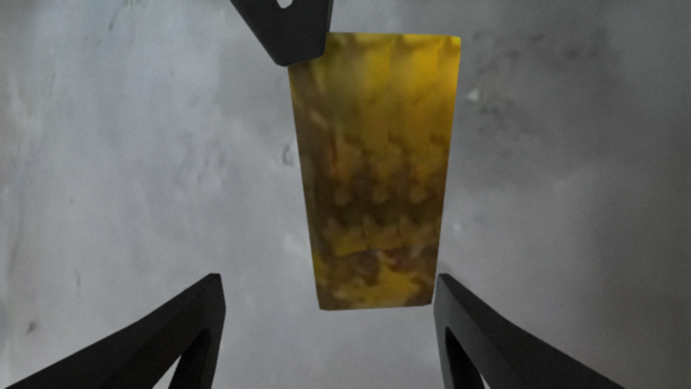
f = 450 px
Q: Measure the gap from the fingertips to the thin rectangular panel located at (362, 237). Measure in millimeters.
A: Approx. 23 mm
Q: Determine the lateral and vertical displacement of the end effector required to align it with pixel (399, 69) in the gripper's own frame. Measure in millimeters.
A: Right 21 mm / up 54 mm
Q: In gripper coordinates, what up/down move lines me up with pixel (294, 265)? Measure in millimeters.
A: Down 152 mm
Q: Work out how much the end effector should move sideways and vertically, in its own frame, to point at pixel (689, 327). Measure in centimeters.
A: Right 18.0 cm / down 8.4 cm
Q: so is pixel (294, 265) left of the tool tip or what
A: Yes
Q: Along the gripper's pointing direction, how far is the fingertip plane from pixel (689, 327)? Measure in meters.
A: Approx. 0.069 m
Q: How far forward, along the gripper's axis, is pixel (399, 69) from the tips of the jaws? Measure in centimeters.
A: Approx. 3.4 cm
